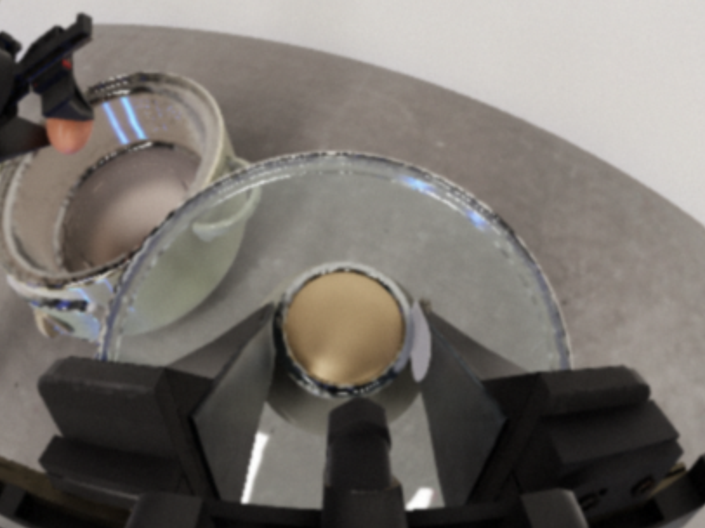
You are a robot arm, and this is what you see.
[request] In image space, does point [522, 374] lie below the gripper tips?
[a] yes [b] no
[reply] [a] yes
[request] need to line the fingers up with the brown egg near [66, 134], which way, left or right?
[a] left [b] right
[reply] [a] left
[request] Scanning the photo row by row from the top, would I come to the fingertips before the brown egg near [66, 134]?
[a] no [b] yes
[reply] [a] no
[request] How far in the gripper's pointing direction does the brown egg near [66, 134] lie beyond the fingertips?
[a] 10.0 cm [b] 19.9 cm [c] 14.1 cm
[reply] [c] 14.1 cm
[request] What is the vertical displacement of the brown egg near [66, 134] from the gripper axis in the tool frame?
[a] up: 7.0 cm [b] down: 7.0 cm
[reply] [a] up: 7.0 cm
